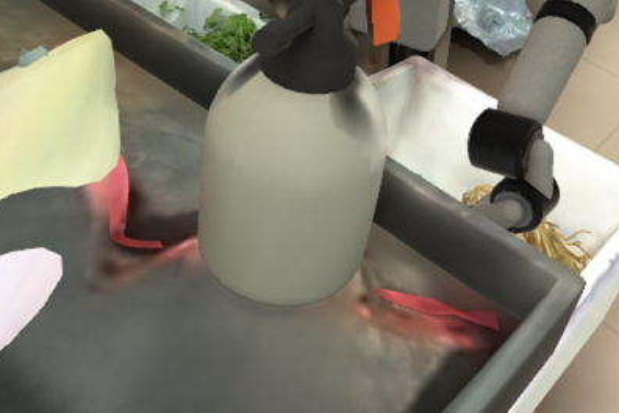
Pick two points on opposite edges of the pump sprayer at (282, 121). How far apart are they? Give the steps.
Actual size ~ 12.2 cm
Edges: (208, 114), (387, 133)
Apparent size = sqrt((387 - 208)**2 + (133 - 114)**2) = 180 px
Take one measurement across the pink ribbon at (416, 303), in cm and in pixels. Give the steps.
Actual size ~ 9.5 cm
Edges: (373, 293), (496, 322)
Apparent size = sqrt((496 - 373)**2 + (322 - 293)**2) = 126 px
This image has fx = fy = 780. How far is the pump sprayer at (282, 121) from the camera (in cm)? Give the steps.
Distance from the camera = focal length * actual size / apparent size = 780 * 12.2 / 180 = 52.9 cm
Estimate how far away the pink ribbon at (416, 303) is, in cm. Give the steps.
Distance from the camera = focal length * actual size / apparent size = 780 * 9.5 / 126 = 58.8 cm
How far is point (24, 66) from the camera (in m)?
0.435
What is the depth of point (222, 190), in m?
0.522
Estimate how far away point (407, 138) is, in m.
1.219
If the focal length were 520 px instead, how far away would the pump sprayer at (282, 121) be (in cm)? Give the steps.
Distance from the camera = focal length * actual size / apparent size = 520 * 12.2 / 180 = 35.2 cm
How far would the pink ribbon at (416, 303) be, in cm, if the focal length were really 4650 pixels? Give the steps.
Distance from the camera = focal length * actual size / apparent size = 4650 * 9.5 / 126 = 350.6 cm
